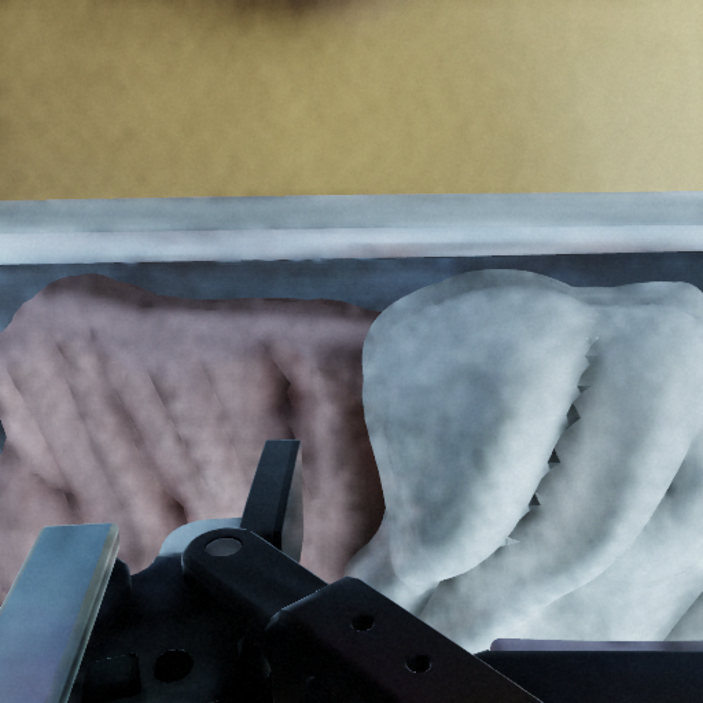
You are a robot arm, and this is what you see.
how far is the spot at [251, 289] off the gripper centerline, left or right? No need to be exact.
Probably 7 cm to the left.
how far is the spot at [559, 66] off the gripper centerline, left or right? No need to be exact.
Probably 3 cm to the right.
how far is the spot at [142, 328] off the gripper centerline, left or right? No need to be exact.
Probably 9 cm to the left.
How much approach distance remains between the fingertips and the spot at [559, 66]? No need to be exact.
Roughly 13 cm ahead of the tips.
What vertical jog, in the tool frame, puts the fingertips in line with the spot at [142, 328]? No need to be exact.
About 1 cm up.
